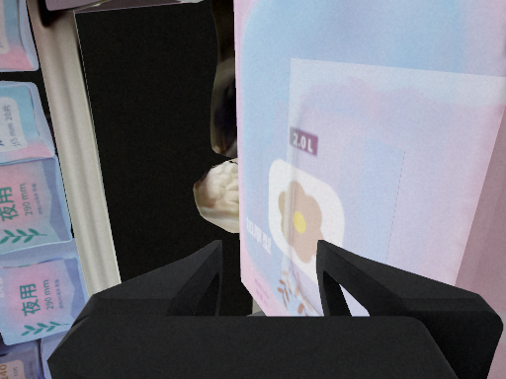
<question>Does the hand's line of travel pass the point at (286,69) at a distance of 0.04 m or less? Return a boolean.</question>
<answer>False</answer>
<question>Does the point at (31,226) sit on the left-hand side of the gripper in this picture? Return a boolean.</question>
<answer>True</answer>
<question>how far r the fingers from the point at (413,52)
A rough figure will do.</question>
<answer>0.10 m</answer>
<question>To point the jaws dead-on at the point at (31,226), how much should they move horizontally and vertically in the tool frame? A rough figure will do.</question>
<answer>Left: 0.31 m / down: 0.14 m</answer>
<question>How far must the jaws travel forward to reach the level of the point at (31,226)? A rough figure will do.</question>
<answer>0.28 m</answer>
